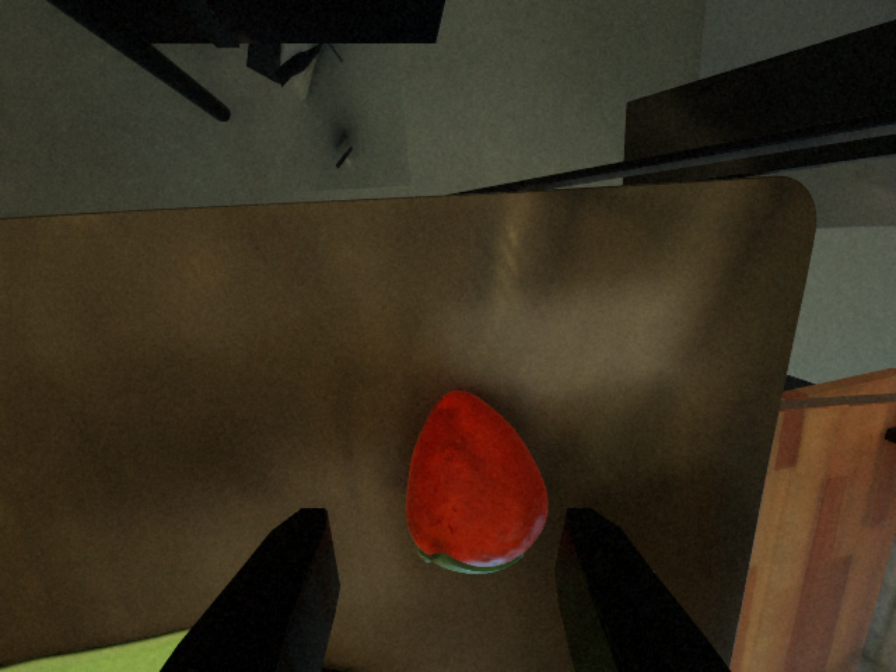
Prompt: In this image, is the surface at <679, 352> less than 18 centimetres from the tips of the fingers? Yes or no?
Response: yes

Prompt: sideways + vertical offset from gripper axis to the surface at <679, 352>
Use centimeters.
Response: right: 8.0 centimetres / up: 3.2 centimetres

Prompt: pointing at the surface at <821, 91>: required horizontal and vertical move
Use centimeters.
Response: right: 10.0 centimetres / up: 10.8 centimetres

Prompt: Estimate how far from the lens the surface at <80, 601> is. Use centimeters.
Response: 11.3 centimetres

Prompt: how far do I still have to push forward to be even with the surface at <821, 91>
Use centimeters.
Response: 4.6 centimetres

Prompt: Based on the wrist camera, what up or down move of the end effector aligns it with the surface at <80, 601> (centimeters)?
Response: down: 3.9 centimetres

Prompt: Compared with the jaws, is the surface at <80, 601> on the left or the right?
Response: left

